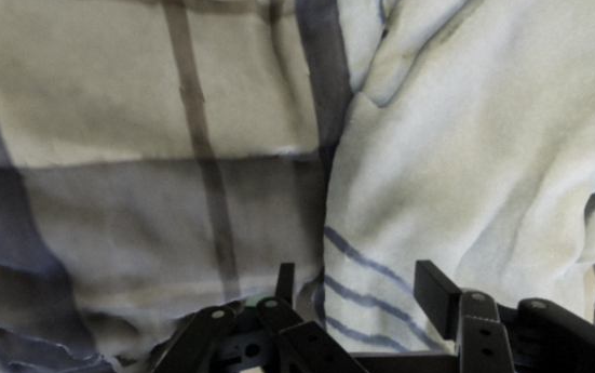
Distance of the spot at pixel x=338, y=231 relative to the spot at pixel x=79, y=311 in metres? Just about 0.145 meters.
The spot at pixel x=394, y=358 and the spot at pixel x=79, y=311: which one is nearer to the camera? The spot at pixel x=394, y=358 is closer.
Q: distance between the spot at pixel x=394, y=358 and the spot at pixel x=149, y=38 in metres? Approximately 0.173 meters.
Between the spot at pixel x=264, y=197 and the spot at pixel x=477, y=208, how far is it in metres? That's roughly 0.126 meters.
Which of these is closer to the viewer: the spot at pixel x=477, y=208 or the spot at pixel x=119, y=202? The spot at pixel x=119, y=202 is in front.
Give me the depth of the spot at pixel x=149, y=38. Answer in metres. It's 0.163 meters away.
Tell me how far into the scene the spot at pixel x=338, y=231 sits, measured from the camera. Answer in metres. Its depth is about 0.181 meters.
